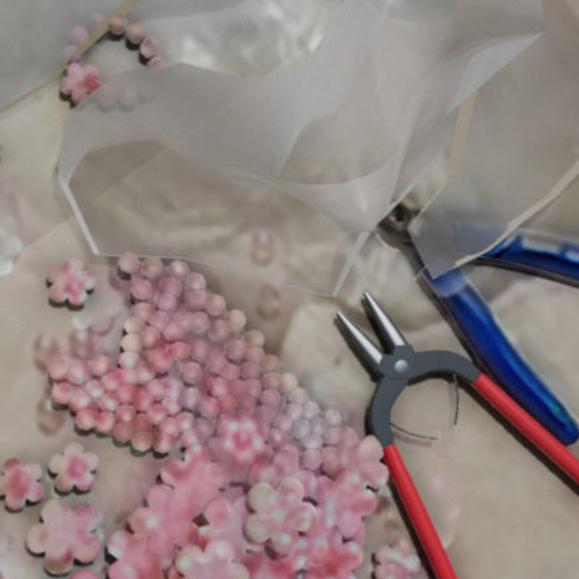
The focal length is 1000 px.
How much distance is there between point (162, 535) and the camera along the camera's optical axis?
370mm

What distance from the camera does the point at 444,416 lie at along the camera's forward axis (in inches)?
16.08

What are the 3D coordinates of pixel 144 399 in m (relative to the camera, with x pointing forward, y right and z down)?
(0.383, -0.056, 0.042)

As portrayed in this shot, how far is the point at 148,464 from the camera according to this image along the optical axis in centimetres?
38.8

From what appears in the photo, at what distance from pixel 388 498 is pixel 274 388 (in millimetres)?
65

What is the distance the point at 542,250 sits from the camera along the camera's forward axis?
417 millimetres

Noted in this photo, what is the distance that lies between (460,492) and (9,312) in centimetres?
19.3

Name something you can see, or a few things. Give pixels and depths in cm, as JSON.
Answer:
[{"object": "large pink flower bead", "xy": [205, 570], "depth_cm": 36.1}, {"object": "red handled pliers", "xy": [412, 363], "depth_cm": 40.2}, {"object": "blue handled cutters", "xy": [541, 407], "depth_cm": 40.6}, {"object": "translucent plastic bag", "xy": [122, 149], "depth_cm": 37.8}]

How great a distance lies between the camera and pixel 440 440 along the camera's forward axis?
1.333 ft

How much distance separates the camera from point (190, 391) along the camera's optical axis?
38.3 cm

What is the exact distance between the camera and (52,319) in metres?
0.393

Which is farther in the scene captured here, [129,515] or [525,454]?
[525,454]

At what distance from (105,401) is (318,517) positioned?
0.092m

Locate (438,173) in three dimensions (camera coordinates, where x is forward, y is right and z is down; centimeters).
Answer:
(42.8, 6.4, -4.9)

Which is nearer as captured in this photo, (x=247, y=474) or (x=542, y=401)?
(x=247, y=474)

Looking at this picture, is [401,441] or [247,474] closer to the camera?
[247,474]

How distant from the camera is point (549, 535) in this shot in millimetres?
405

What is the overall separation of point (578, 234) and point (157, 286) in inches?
7.15
